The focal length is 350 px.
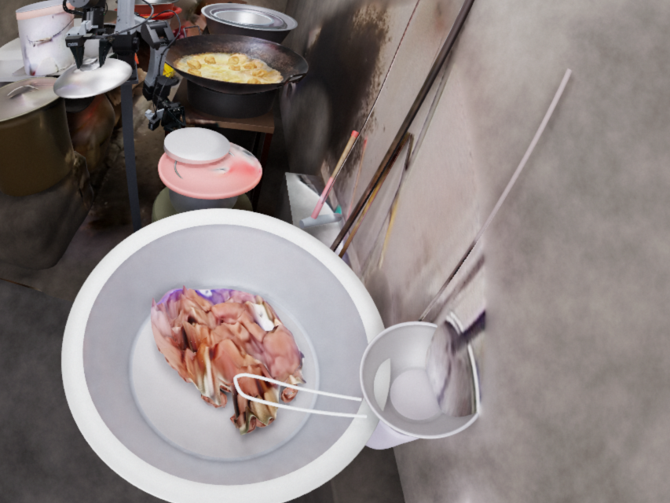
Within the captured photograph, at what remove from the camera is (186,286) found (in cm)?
93.5

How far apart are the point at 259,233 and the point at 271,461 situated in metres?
0.59

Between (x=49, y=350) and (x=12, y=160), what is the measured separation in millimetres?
811

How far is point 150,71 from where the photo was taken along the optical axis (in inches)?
41.00

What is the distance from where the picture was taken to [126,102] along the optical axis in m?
0.99

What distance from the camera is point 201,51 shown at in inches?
56.24

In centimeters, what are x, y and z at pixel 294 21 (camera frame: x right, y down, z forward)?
(-21.4, -146.7, 188.4)

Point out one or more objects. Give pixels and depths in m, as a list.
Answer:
- light grey container (417, 400): 0.728 m
- raw meat (283, 354): 0.877 m

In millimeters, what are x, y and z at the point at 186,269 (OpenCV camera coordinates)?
(-416, 49, 918)

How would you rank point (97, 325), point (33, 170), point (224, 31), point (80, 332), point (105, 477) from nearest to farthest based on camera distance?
1. point (80, 332)
2. point (97, 325)
3. point (105, 477)
4. point (33, 170)
5. point (224, 31)

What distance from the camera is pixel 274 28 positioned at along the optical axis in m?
1.77

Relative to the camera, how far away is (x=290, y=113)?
2412 millimetres

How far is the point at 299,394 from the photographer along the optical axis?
2.788 ft

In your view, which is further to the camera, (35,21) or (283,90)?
(283,90)

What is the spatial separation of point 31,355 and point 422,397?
57.94 inches

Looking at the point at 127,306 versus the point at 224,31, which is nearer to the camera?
the point at 127,306

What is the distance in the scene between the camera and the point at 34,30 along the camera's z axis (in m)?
0.90

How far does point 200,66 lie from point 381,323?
1358mm
